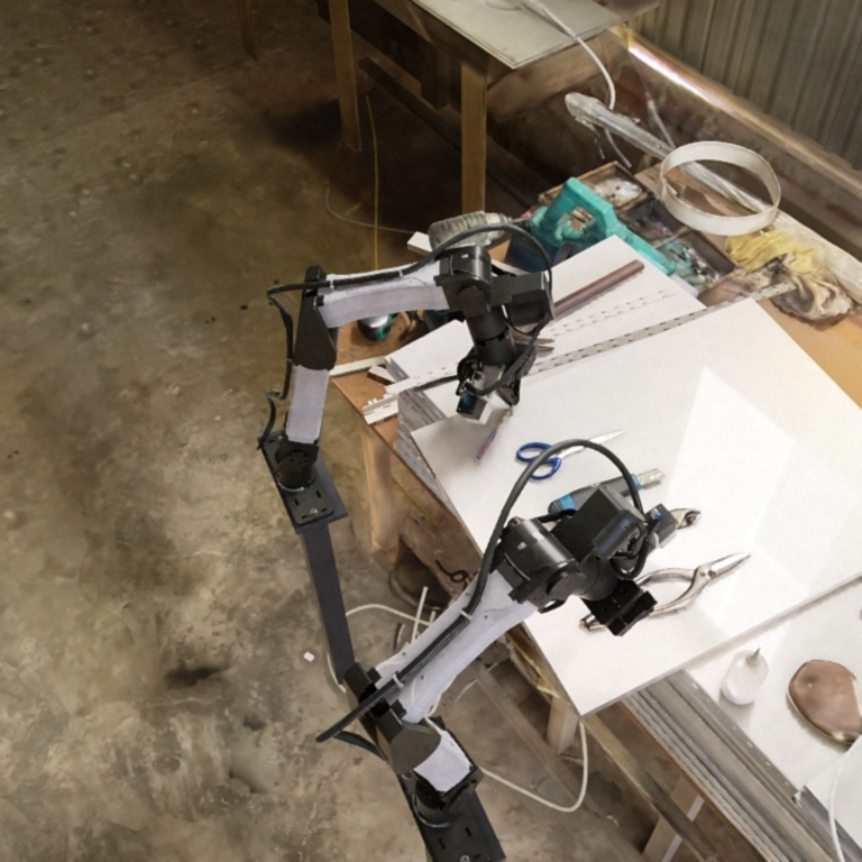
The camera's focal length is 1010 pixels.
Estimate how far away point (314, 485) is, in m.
1.769
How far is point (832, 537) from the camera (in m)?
1.426
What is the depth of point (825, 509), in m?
1.455
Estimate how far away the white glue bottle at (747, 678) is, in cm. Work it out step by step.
Actual size ~ 4.5 cm
Endpoints: (727, 668), (761, 685)
Size in the image = sqrt((761 - 727)**2 + (685 - 668)**2) = 38 px
Depth = focal length * actual size / size in the image = 1010 * 4.5 / 38 = 119.6 cm
